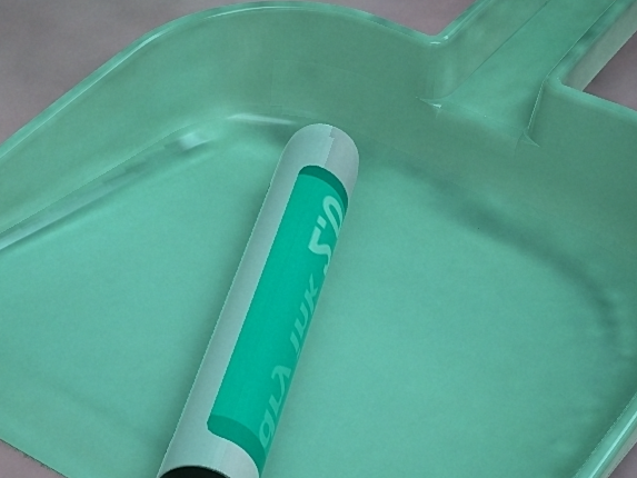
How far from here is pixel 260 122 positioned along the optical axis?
1.388 ft

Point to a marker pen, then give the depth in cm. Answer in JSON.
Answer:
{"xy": [306, 170], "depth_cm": 38.2}

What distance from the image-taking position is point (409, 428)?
0.346 m

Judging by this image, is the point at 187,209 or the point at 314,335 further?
the point at 187,209

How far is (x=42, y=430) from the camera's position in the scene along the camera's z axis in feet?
1.118

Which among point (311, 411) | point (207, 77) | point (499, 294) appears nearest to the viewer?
point (311, 411)

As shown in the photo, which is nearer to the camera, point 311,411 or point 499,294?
point 311,411

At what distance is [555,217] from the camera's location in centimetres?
39.7

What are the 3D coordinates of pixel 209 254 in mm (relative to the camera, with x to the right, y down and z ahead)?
(-22, 3, 386)

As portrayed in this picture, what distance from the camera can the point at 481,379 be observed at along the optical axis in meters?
0.359

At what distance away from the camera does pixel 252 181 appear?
40.8cm

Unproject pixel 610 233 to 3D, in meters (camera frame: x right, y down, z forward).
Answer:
(0.059, -0.001, 0.391)

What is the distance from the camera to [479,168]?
0.405 meters

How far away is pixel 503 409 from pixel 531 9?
110mm

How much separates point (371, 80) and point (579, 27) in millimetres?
48

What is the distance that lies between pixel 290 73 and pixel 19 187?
6.9 centimetres

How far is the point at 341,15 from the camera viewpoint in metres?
0.411

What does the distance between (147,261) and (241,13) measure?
2.51 inches
